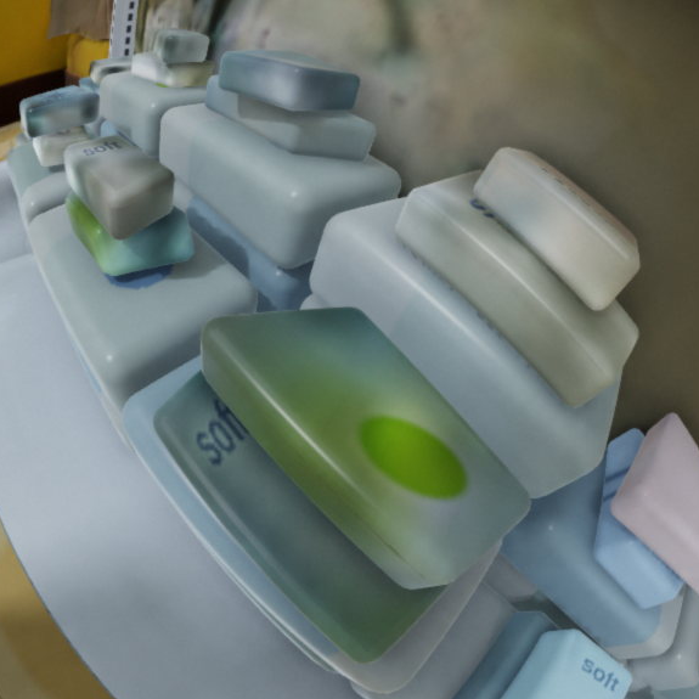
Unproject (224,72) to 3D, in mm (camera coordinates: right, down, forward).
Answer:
(-68, -154, 155)

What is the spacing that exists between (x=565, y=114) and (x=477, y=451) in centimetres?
17.0

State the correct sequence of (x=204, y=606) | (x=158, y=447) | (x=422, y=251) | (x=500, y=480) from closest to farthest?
(x=500, y=480), (x=158, y=447), (x=422, y=251), (x=204, y=606)

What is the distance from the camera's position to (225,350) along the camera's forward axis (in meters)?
0.091

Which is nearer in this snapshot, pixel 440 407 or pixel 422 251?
pixel 440 407

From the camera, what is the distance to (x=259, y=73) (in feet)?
0.484

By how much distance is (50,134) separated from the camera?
7.33 inches

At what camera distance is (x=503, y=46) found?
0.445ft

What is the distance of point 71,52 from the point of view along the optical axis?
695mm

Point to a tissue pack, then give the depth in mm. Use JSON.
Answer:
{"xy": [113, 181], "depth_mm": 124}

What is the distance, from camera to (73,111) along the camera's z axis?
184 mm

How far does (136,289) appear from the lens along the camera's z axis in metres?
0.159

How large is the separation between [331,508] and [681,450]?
17.8 cm

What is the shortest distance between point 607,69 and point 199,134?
226mm

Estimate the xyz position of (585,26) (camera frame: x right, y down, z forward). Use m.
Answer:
(0.117, -0.160, 0.104)

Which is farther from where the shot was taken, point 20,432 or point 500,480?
point 20,432

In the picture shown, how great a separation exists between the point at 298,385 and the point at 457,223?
82mm

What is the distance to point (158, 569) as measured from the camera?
168 mm
